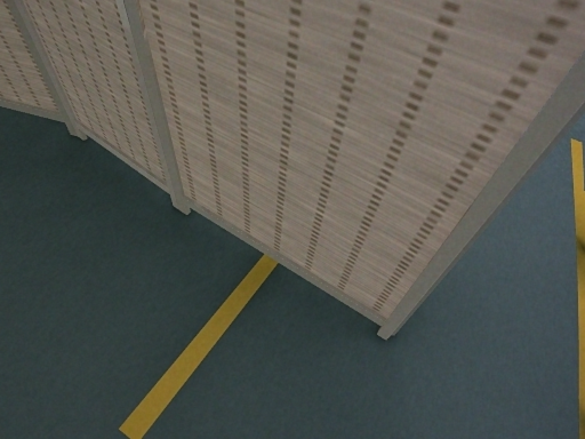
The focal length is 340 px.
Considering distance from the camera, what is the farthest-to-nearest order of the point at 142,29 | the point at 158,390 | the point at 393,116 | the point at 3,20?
the point at 3,20 → the point at 158,390 → the point at 142,29 → the point at 393,116

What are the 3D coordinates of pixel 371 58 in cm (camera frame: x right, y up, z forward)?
(9.8, 19.8, 41.5)

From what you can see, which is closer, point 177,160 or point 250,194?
point 250,194

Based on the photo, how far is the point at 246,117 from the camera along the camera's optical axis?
603 millimetres

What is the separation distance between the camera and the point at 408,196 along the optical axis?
51.2cm

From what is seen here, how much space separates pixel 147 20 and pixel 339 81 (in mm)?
376

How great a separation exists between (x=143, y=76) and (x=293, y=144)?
1.176 feet

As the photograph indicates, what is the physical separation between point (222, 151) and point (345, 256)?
340 millimetres

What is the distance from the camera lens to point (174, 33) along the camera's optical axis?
1.876 ft

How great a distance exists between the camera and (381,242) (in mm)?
616

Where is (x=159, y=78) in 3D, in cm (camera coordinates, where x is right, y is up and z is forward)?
(-26.5, 28.1, 67.0)

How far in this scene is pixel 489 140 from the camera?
0.39 m

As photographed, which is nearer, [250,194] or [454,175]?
[454,175]

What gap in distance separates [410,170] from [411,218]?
0.09m

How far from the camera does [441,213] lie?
49.6 cm

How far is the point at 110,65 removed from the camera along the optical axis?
75.9 centimetres

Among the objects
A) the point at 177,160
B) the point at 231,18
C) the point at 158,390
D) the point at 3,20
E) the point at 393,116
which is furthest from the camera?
the point at 3,20

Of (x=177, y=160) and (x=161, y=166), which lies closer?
(x=177, y=160)

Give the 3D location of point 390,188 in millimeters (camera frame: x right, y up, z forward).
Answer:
(152, 49, 524)

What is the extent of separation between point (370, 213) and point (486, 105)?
25.3cm

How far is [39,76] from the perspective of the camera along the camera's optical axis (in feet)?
3.30

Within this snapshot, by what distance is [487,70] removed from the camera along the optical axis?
35.0cm

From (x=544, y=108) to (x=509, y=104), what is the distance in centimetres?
3.3
